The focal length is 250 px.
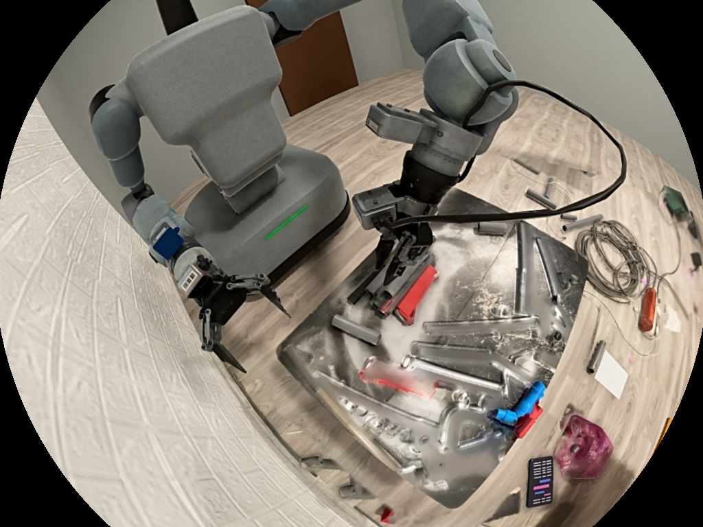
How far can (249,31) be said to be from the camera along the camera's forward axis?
0.296 m

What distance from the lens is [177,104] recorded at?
11.79 inches

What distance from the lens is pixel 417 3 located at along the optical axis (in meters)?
0.180

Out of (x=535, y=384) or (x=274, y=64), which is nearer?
(x=535, y=384)

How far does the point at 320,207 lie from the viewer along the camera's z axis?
757mm

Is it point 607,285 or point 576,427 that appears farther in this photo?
point 607,285

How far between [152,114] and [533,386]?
79.7 cm

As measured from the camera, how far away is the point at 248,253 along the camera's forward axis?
0.660 metres

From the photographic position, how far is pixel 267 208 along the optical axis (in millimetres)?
681

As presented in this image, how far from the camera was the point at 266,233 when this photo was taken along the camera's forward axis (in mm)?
673

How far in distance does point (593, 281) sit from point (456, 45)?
86.5cm

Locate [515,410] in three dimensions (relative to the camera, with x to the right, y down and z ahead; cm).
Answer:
(25.0, 22.5, 27.0)

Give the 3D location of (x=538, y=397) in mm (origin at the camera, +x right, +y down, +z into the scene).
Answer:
(288, 207, 262)

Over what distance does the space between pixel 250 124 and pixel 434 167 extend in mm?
420

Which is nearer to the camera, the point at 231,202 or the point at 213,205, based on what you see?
the point at 231,202

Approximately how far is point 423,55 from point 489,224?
371 mm

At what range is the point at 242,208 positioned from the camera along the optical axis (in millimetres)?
688
